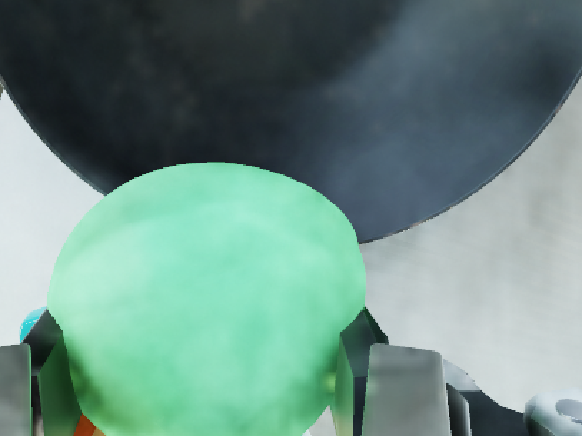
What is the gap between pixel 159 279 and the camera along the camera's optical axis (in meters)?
0.103

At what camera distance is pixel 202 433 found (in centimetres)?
11.1

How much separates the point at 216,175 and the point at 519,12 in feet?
0.413

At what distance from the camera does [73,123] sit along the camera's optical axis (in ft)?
0.574

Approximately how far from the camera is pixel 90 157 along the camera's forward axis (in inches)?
6.74

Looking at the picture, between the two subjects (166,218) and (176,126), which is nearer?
(166,218)

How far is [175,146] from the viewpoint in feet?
0.673

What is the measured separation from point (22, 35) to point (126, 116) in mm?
43

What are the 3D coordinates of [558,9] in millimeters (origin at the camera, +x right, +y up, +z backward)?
(75, 60, -186)

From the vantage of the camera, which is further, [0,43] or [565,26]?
[565,26]

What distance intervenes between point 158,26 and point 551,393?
16.8cm

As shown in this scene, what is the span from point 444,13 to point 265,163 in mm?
79

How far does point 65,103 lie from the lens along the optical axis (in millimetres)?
177

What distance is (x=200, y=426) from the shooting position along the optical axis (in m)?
0.110

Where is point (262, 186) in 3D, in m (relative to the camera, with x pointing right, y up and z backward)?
(-0.005, 0.006, -0.118)

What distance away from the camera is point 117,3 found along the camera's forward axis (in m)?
0.205

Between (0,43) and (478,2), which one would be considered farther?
(478,2)
